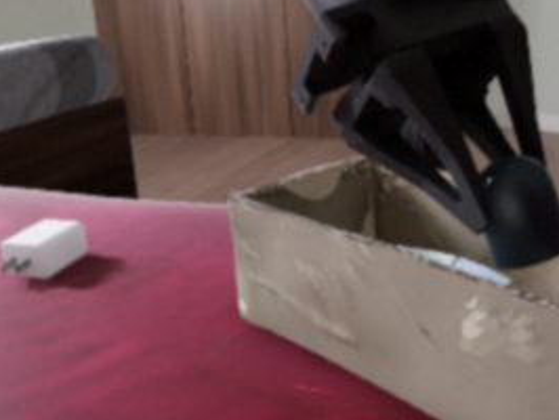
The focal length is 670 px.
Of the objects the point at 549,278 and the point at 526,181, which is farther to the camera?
the point at 549,278

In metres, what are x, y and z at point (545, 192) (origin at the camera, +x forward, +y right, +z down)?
(0.259, 0.108, -0.010)

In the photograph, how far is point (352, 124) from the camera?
298 millimetres

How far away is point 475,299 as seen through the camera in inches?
9.37

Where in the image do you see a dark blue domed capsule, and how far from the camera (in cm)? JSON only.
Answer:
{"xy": [536, 219], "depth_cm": 25.8}

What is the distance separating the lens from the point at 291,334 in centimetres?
33.3

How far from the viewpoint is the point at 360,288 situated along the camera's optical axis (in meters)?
0.285

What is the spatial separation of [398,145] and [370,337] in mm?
86

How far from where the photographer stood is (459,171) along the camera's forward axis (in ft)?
0.869

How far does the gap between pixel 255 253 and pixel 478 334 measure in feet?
0.442

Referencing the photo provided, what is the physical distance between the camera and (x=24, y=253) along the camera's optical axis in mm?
429

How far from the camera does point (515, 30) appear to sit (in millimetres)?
276

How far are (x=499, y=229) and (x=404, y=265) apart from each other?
0.044 metres

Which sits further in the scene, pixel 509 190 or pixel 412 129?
pixel 412 129

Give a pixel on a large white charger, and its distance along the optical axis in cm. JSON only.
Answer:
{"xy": [36, 257], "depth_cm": 42.5}

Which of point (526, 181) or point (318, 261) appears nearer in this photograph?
point (526, 181)

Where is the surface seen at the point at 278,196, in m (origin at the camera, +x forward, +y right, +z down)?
(0.367, -0.001, -0.007)

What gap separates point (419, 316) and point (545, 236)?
6.2cm

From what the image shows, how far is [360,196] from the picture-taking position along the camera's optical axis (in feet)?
1.365
